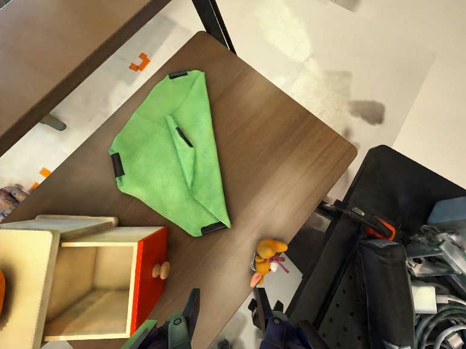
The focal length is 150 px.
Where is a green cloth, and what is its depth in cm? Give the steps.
Location: (148, 162)
Endpoints: (152, 89), (176, 224)
Size in the image = √((176 - 152)² + (224 - 89)²) = 137 px
Real size ≈ 28.6 cm
Depth = focal length × real size / size in the image = 150 × 28.6 / 137 = 31.3 cm
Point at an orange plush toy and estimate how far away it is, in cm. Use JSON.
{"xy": [269, 259], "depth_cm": 24.6}
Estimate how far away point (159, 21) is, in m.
1.165
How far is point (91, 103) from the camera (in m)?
1.084
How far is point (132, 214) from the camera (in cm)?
28.9
